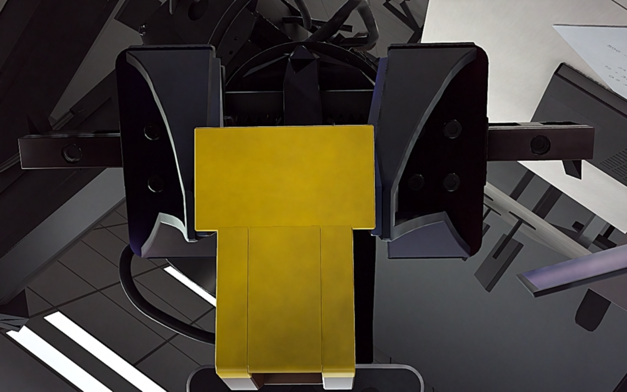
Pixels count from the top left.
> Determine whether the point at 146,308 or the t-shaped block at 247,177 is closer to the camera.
It looks like the t-shaped block at 247,177 is nearer.
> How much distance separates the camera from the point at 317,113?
Its depth is about 19.5 centimeters.
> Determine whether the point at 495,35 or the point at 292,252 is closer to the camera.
The point at 292,252, I think.
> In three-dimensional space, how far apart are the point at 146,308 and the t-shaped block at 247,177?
roughly 10.4 centimeters
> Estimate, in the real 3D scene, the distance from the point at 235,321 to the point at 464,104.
~10.0 centimeters
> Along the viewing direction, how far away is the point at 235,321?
Estimated at 11.8 centimeters.
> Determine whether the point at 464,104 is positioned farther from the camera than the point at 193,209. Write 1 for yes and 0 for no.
1
